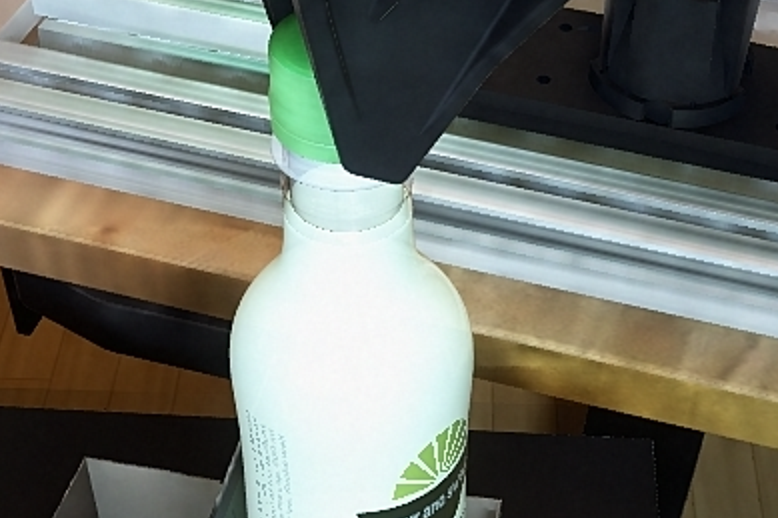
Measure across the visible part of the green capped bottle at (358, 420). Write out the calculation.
Real size: about 4.5 cm
Edge pixels: (238, 415), (467, 425)
Size in the image = sqrt((467 - 238)^2 + (425 - 415)^2) = 229 px
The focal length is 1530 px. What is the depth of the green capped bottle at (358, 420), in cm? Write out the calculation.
Distance from the camera = focal length * real size / size in the image = 1530 * 4.5 / 229 = 30.1 cm
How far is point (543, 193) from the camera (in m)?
0.624
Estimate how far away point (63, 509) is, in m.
0.385
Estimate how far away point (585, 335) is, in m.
0.620
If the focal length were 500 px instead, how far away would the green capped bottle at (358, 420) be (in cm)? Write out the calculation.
Distance from the camera = focal length * real size / size in the image = 500 * 4.5 / 229 = 9.8 cm
